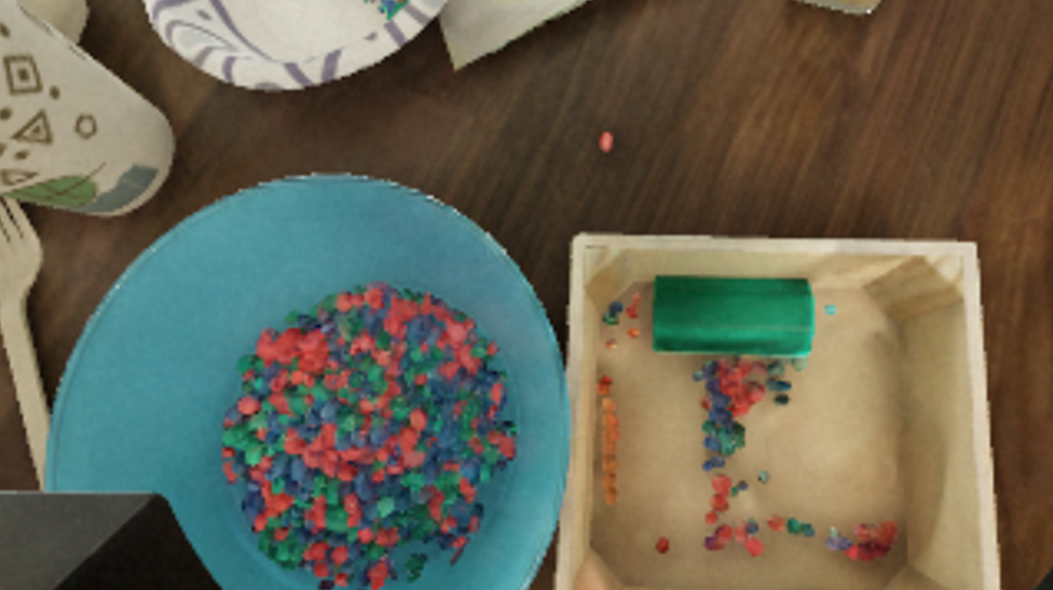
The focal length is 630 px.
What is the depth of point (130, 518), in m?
0.048
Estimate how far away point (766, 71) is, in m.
0.287
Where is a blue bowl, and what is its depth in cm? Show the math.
Pixel: (144, 432)
Edge pixels: (57, 389), (568, 389)
Size in the image = 568 - 57 = 511 px
Real size ≈ 17.4 cm
Depth = focal length · real size / size in the image = 630 · 17.4 / 511 = 21.5 cm
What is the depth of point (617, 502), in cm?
25.2
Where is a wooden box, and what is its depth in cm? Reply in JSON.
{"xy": [855, 399], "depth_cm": 25.3}
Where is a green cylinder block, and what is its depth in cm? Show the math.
Pixel: (756, 313)
Edge pixels: (652, 313), (814, 319)
Size in the image = √((814 - 652)² + (319 - 313)²) = 162 px
Real size ≈ 5.9 cm
Depth = focal length · real size / size in the image = 630 · 5.9 / 162 = 22.9 cm
